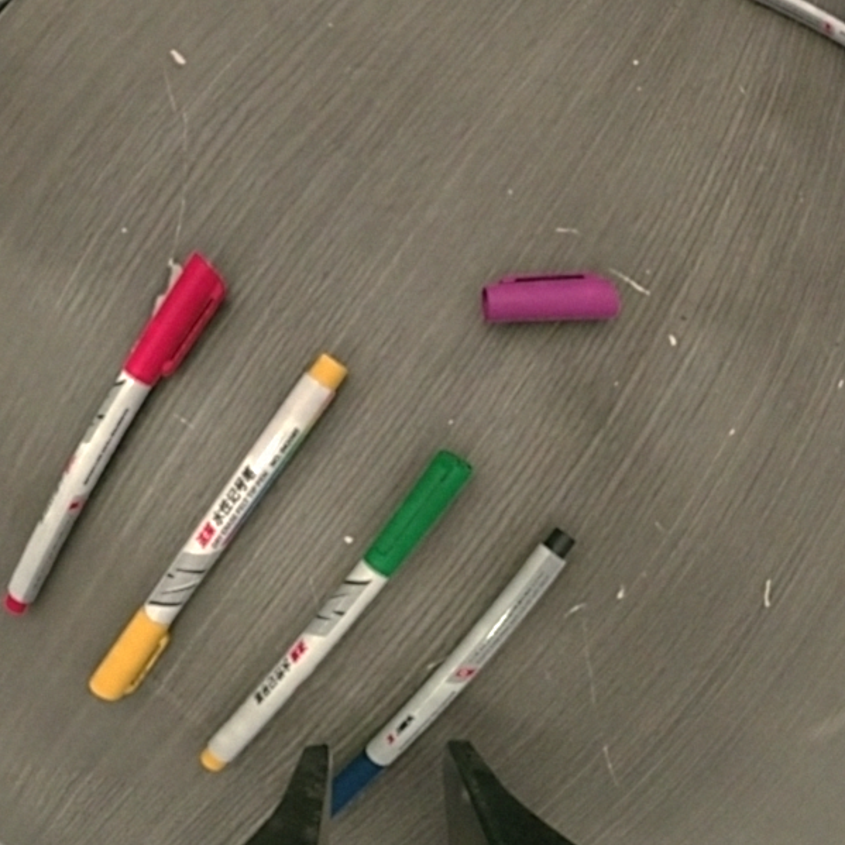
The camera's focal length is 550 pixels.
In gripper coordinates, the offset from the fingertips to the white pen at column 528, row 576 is 4 cm to the right, 5 cm up and 3 cm forward.
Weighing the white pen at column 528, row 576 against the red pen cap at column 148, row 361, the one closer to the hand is the white pen.
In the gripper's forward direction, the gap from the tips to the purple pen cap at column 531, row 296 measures 2 cm.
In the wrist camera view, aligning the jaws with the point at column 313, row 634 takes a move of 2 cm to the left and 3 cm up.
